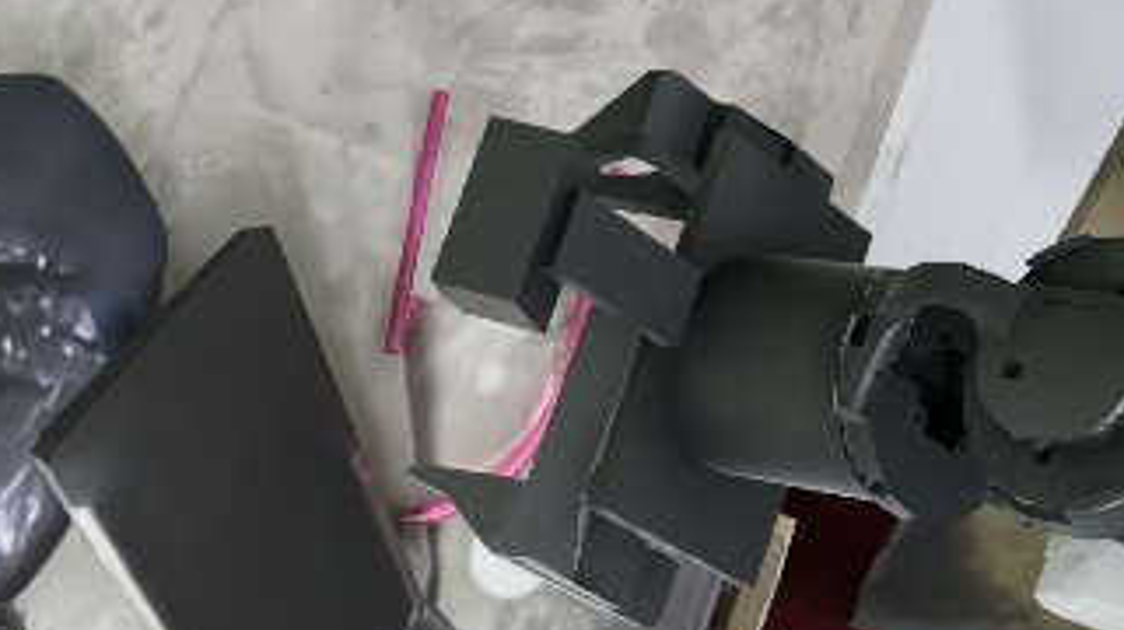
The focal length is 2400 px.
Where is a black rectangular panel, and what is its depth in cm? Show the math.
Location: (218, 446)
Opposite edges: (138, 626), (374, 478)
Span in the image = sqrt((374 - 138)^2 + (626 - 478)^2) = 279 px
Real span ≈ 8.8 cm
Distance = focal length * real span / span in the image = 2400 * 8.8 / 279 = 75.7 cm
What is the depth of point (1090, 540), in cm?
51.4
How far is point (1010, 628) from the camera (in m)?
1.291
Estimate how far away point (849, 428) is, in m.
0.555
